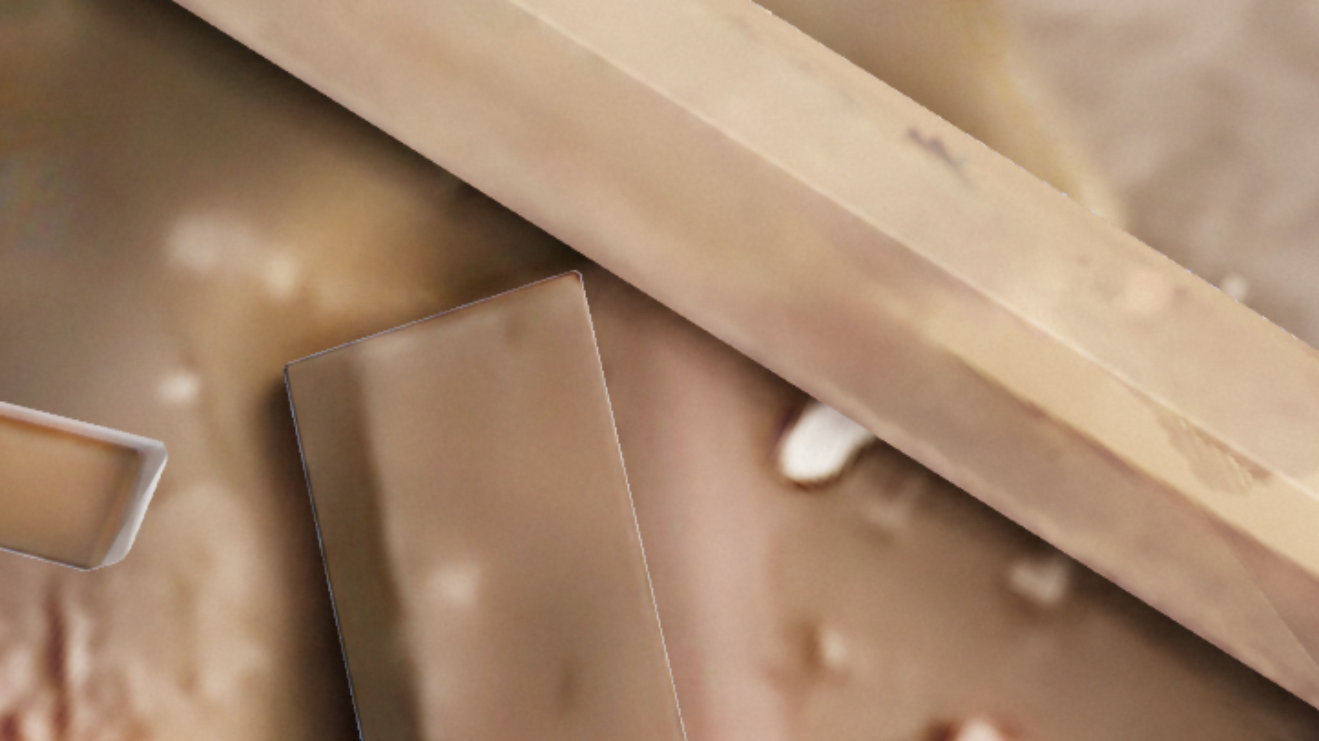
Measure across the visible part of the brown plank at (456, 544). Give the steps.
Actual size: about 6.0 cm
Endpoints: (326, 574), (632, 504)
Size in the image = sqrt((632 - 326)^2 + (574 - 504)^2) = 314 px
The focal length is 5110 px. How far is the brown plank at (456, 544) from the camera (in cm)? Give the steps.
Depth = focal length * actual size / size in the image = 5110 * 6.0 / 314 = 97.6 cm
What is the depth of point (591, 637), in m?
0.93
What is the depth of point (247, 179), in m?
0.97
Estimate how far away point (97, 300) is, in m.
0.97
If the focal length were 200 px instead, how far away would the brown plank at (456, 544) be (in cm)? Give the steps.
Depth = focal length * actual size / size in the image = 200 * 6.0 / 314 = 3.8 cm
